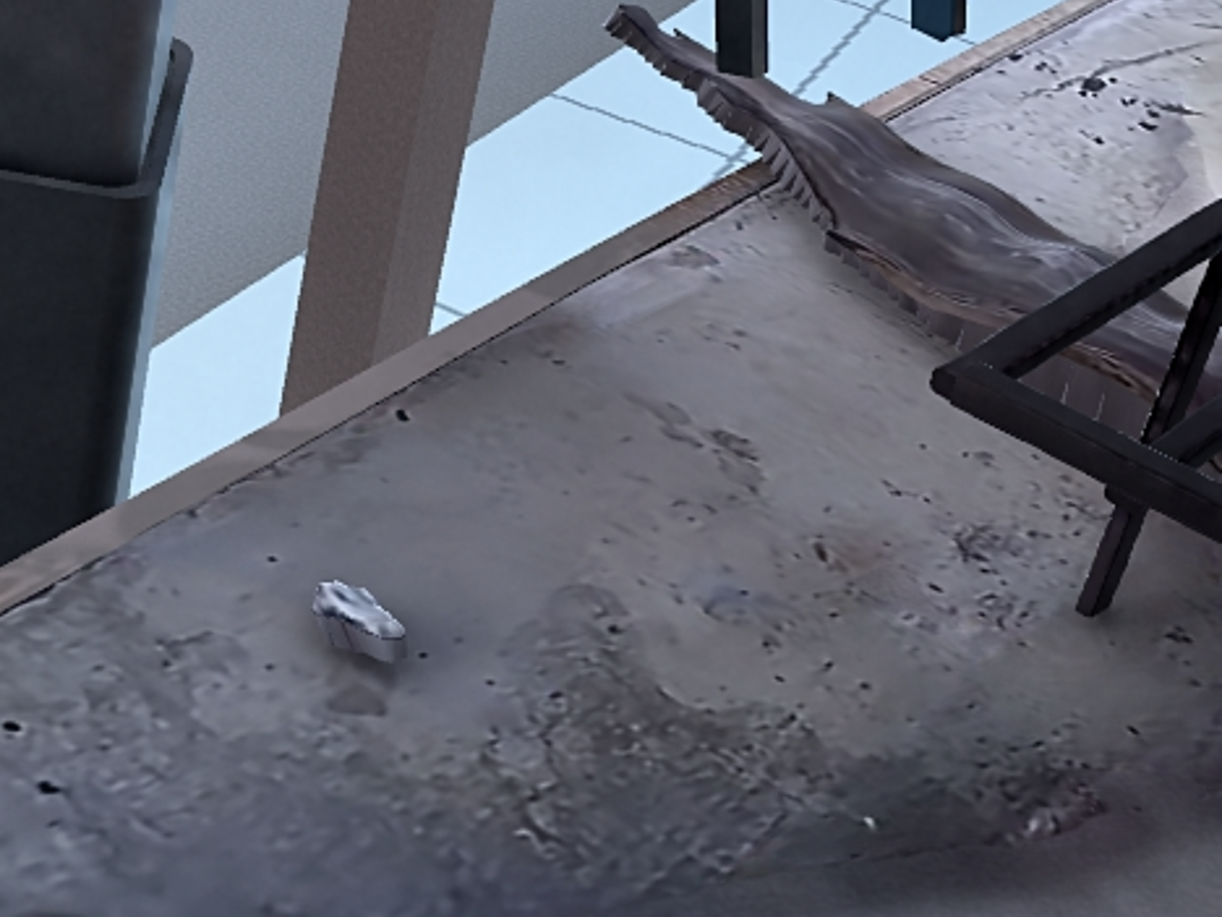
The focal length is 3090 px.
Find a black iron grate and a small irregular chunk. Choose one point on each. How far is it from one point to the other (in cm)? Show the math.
Black iron grate: pixel (1019, 414), depth ≈ 73.1 cm
Small irregular chunk: pixel (361, 612), depth ≈ 84.7 cm
Difference in the image plane ≈ 16.8 cm
Depth difference = 84.7 - 73.1 = 11.6 cm
Straight-line distance = √(difference in the image plane² + depth difference²) = √(16.8² + 11.6²) = 20.4 cm
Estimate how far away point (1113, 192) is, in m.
1.196
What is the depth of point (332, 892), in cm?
76.3
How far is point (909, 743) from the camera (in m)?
0.858
